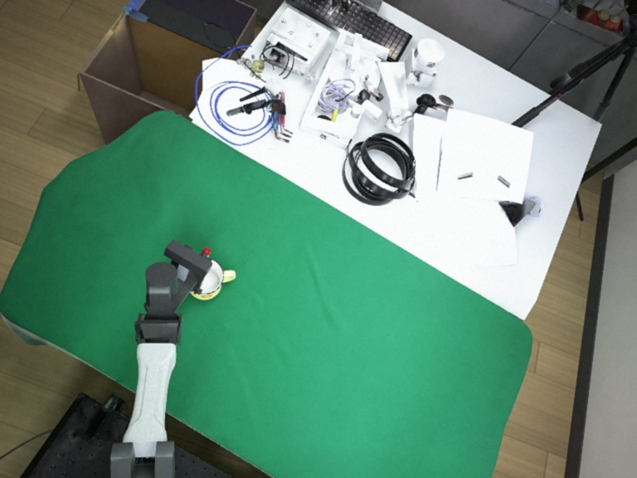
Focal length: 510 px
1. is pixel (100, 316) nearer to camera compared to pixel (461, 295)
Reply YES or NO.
YES.
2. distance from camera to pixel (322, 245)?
The camera is 1.46 meters from pixel (322, 245).
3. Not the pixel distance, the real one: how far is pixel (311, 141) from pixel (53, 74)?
roughly 1.41 meters
